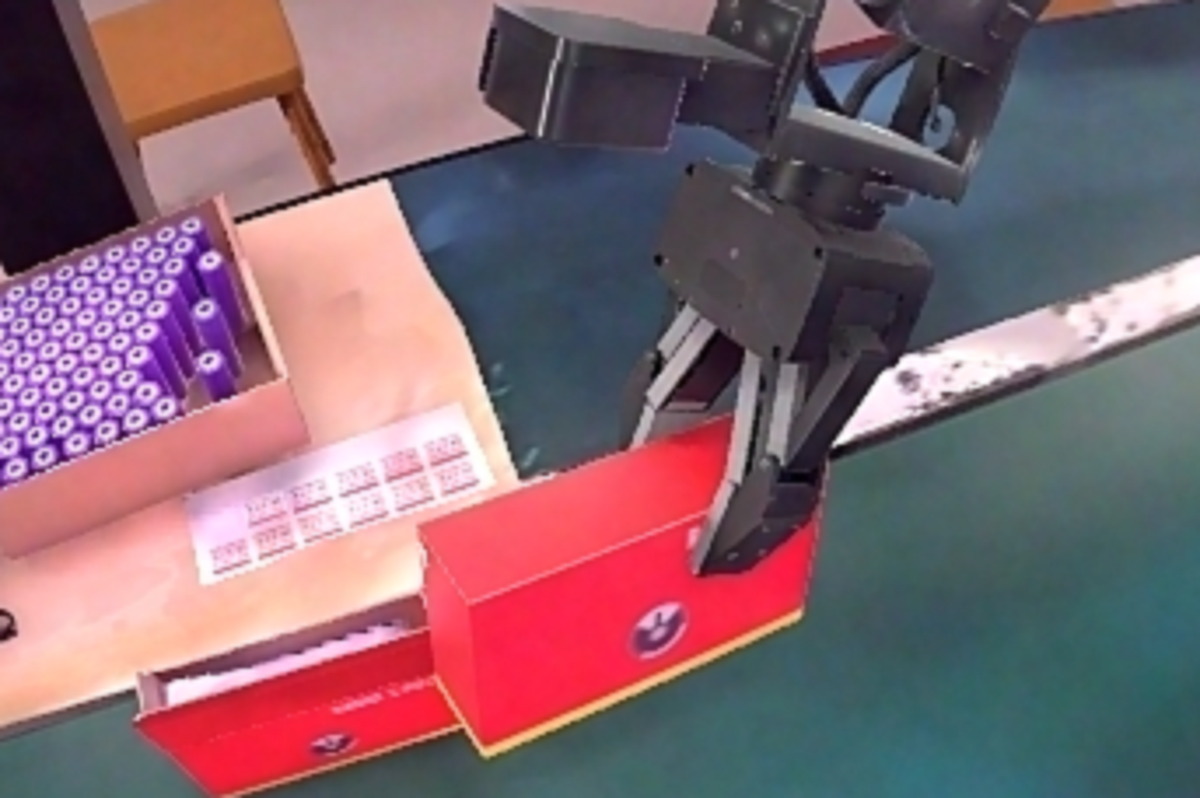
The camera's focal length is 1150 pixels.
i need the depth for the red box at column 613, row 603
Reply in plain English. Roughly 398 mm.
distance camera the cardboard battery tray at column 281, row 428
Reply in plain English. That's 686 mm.
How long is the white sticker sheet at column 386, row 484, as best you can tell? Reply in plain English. My estimate is 184 mm.
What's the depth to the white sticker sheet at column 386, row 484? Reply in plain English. Approximately 688 mm.
